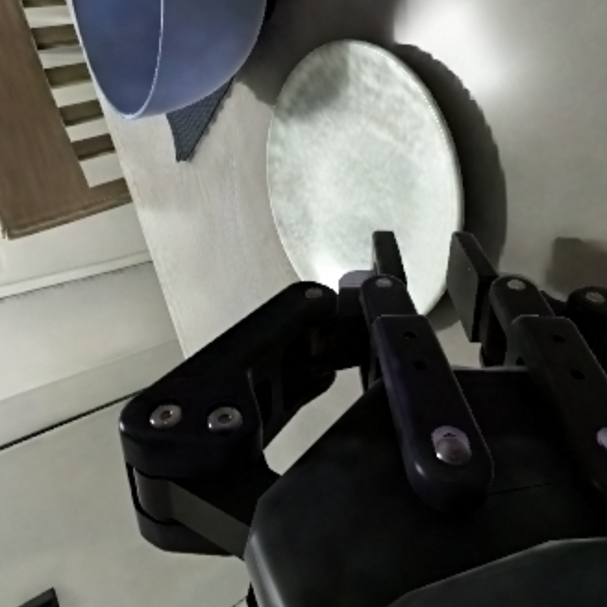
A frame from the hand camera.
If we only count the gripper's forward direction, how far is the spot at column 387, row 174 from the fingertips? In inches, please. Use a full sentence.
In the pointing direction, the distance still to close between the jaws and the spot at column 387, row 174 is 2.3 in.

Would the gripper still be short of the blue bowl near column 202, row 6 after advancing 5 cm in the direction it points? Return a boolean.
true

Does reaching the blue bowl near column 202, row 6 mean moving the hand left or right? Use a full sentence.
Relative to the gripper, the blue bowl near column 202, row 6 is on the left.

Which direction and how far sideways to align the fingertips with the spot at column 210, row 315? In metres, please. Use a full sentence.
The lateral move that lines the hand up with the spot at column 210, row 315 is 0.148 m to the left.

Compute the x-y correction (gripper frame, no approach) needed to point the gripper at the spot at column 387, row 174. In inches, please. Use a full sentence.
The alignment correction needed for the spot at column 387, row 174 in the tool frame is 0.2 in to the left and 0.5 in up.

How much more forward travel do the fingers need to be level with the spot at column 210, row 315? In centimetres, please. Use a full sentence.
Moving straight along its axis, the tool tip reaches the level of the spot at column 210, row 315 after 22.6 cm.

